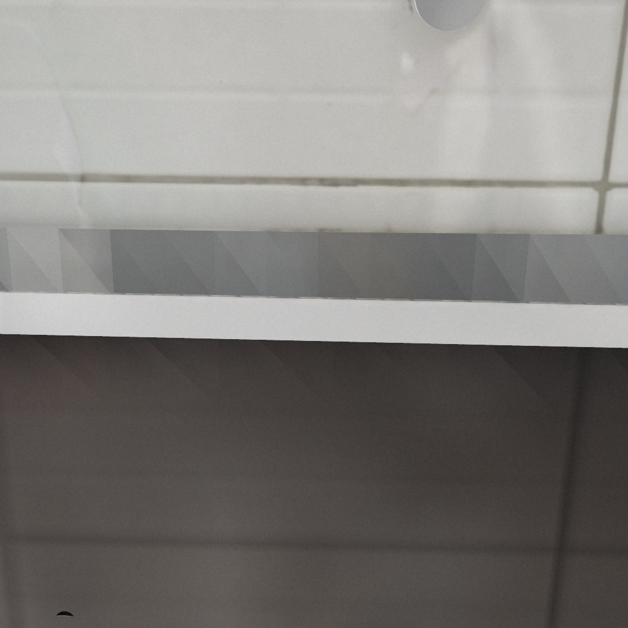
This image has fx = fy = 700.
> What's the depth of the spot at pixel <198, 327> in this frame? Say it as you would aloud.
Five hundred ninety-five millimetres
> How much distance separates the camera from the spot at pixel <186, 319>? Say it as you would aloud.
Five hundred ninety-four millimetres
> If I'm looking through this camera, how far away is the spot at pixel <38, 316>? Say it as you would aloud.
Five hundred ninety-six millimetres
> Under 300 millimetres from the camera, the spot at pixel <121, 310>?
No
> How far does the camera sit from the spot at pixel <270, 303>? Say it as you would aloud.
Five hundred eighty-nine millimetres
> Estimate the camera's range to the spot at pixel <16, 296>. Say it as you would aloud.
Five hundred ninety-two millimetres
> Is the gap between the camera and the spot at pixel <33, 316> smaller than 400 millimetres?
No
